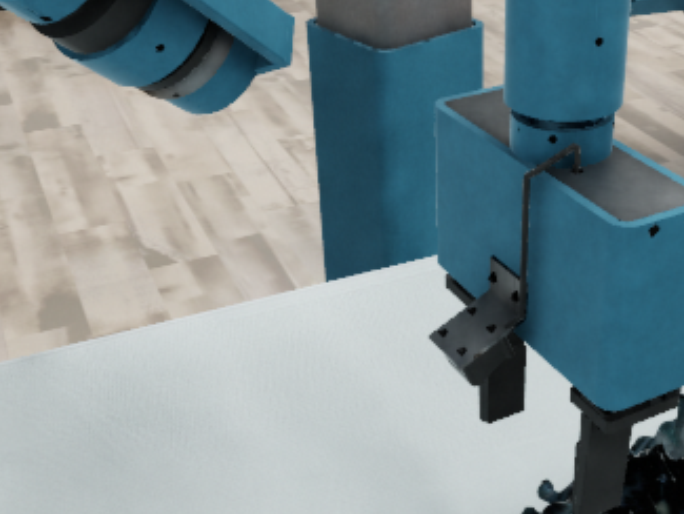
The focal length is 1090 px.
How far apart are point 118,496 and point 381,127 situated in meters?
0.54

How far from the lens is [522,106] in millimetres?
418

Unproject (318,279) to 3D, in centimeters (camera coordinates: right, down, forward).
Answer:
(-4.8, 4.7, 235.2)

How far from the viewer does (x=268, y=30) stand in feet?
2.03

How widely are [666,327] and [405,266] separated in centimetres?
47.5

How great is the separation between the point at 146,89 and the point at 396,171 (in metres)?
0.53

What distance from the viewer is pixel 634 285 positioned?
39.3cm

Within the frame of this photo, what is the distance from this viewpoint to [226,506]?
652mm

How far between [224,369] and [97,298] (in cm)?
161.8

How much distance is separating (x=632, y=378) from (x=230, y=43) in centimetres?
31.5

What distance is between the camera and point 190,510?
651mm

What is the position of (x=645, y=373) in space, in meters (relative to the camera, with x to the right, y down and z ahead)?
(0.118, 0.046, 0.418)

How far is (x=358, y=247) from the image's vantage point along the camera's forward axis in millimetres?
1217

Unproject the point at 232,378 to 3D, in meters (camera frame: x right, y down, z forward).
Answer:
(-0.074, 0.083, 0.763)

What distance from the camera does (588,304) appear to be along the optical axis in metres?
0.41

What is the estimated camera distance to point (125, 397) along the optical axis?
2.469ft

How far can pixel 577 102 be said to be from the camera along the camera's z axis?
0.41m
